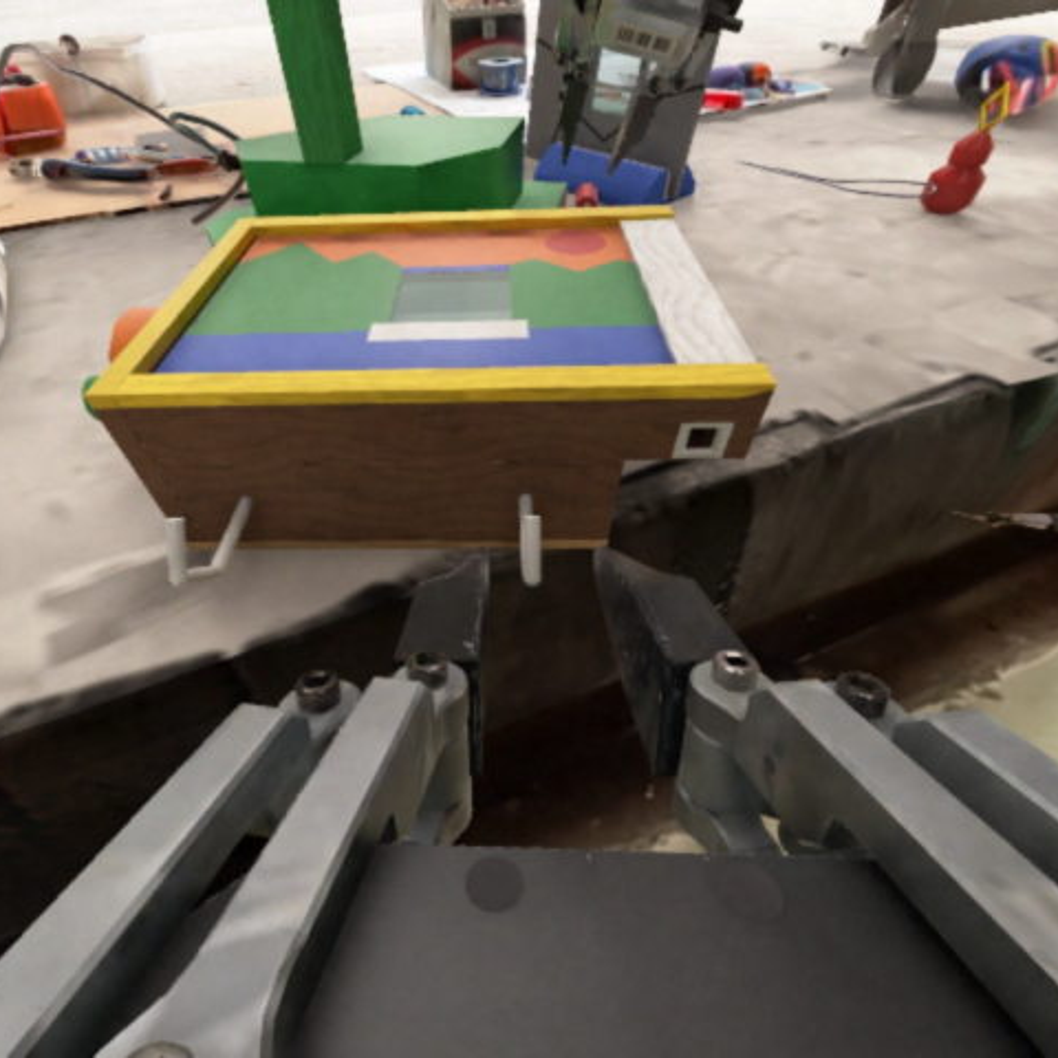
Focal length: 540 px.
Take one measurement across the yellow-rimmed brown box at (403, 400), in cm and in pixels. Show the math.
Actual span ≈ 17.9 cm
Edges: (95, 410), (775, 389)
Apparent span = √((775 − 95)² + (410 − 389)²) = 680 px
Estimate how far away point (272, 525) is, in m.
0.181
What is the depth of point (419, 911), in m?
0.041
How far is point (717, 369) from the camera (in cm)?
14.2
